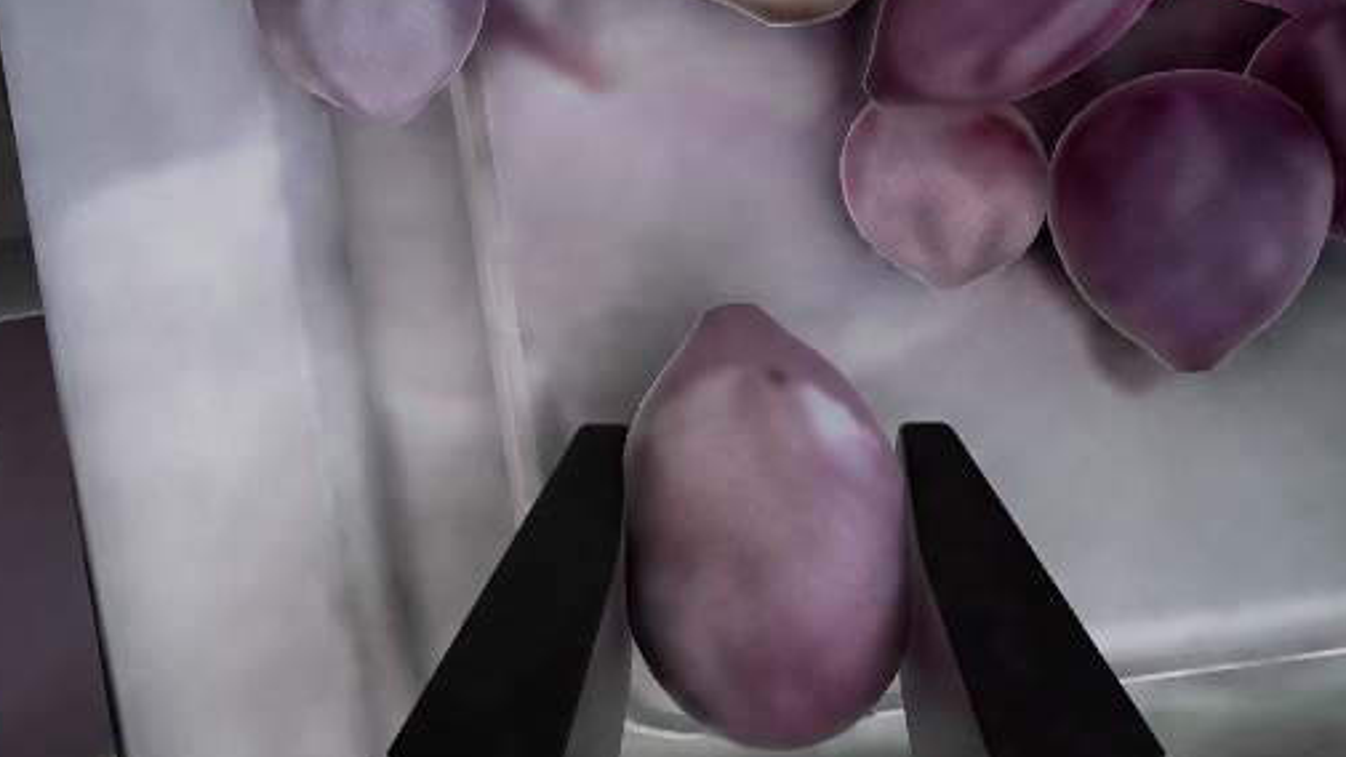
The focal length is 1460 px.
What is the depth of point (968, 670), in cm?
9.4
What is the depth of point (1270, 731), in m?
0.158
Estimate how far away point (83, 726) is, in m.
0.677
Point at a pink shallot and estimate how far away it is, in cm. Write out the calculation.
Position in the image: (723, 505)
Edge pixels: (767, 311), (767, 751)
Size in the image = 751 - 311 = 440 px
True size ≈ 3.2 cm
Distance = focal length · true size / size in the image = 1460 · 3.2 / 440 = 10.6 cm
